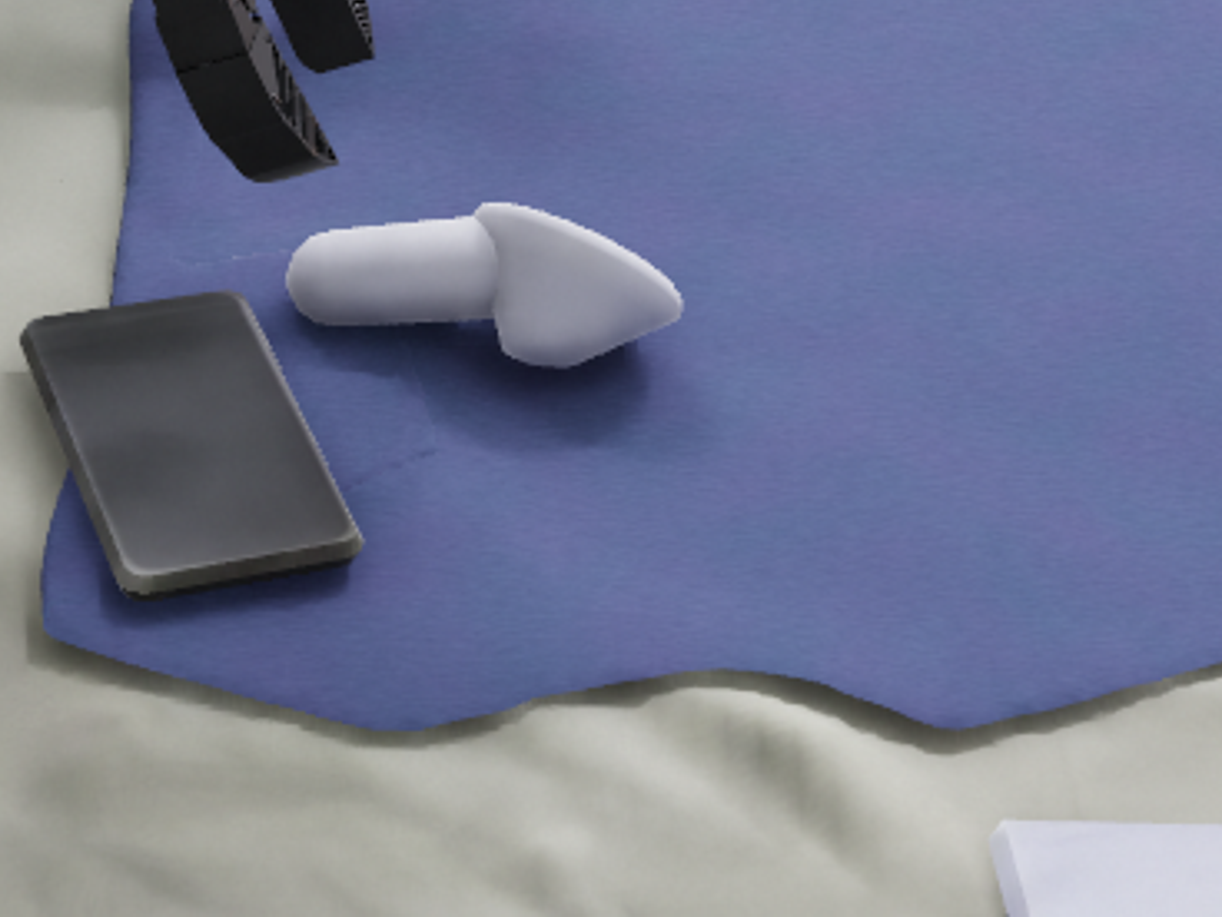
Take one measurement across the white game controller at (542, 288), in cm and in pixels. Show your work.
Actual size ~ 13.5 cm
Opposite edges: (306, 242), (680, 315)
Size in the image = sqrt((680 - 306)**2 + (315 - 242)**2) = 381 px
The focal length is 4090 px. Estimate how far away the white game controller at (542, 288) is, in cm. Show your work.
Distance from the camera = focal length * actual size / size in the image = 4090 * 13.5 / 381 = 144.9 cm
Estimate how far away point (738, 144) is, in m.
1.561
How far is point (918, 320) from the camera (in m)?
1.466
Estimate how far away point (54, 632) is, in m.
1.297
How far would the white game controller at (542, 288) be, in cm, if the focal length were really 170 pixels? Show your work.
Distance from the camera = focal length * actual size / size in the image = 170 * 13.5 / 381 = 6.0 cm
